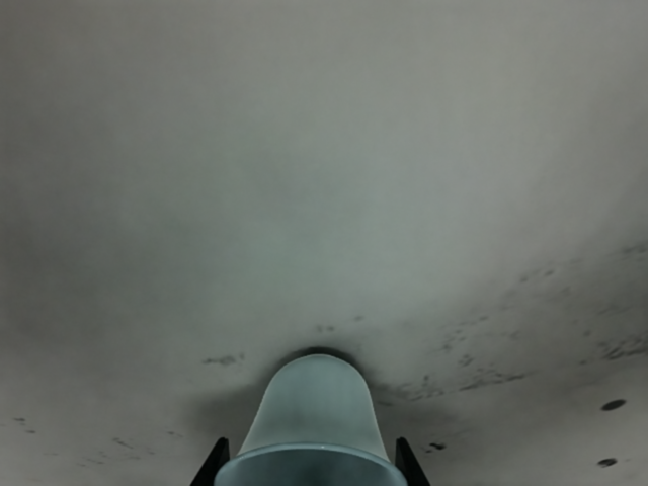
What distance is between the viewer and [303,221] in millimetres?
91

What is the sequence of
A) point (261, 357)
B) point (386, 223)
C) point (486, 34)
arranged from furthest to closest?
point (261, 357), point (386, 223), point (486, 34)

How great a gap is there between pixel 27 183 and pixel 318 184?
0.081 meters

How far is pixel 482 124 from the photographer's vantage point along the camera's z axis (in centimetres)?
7.7

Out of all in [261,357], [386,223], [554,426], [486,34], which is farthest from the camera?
[554,426]

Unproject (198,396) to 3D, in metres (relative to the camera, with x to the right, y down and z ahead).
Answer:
(-0.056, 0.068, 0.135)

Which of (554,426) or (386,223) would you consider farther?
(554,426)

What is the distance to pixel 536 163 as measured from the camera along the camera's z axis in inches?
3.26

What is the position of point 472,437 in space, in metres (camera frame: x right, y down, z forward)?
(0.076, 0.100, 0.155)

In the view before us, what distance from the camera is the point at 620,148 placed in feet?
0.265

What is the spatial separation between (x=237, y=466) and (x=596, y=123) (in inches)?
5.40

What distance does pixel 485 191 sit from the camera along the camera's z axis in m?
0.087

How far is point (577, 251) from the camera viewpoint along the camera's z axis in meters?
0.097

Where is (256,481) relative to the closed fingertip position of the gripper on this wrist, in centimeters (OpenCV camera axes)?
(-2.0, 1.0, 0.0)

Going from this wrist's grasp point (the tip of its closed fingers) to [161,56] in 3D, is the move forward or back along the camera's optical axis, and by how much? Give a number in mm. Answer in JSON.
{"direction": "back", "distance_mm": 32}

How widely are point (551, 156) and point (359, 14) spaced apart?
62mm

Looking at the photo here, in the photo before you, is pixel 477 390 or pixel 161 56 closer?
pixel 161 56

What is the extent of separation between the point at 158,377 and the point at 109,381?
21 millimetres

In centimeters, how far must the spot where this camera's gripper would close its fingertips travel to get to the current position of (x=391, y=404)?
5.1

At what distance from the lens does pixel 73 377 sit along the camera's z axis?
127 mm

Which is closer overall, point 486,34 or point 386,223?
point 486,34

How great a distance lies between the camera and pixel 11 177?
8.4cm

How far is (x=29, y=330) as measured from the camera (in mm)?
113

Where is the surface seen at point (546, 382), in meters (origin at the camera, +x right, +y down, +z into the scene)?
(0.097, 0.061, 0.132)

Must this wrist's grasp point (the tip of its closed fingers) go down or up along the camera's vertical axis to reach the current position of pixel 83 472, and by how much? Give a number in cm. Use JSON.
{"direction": "down", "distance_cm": 5.9}

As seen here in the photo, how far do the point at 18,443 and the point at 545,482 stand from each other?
0.292 metres

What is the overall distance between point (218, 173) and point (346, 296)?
5.8 centimetres
